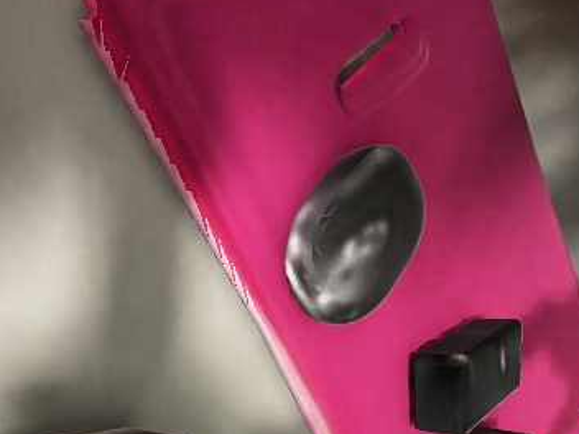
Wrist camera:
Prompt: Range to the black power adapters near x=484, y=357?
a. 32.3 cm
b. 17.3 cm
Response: a

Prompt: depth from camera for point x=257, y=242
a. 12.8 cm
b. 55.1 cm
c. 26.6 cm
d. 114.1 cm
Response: c

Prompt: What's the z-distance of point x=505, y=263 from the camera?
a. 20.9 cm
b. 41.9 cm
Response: b

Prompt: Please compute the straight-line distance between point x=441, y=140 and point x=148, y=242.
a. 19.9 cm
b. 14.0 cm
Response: a

